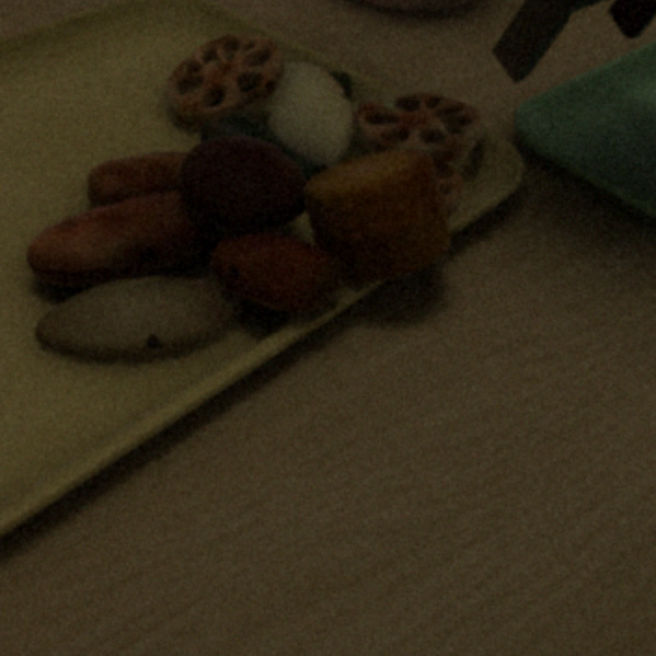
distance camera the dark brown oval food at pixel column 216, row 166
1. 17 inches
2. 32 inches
1

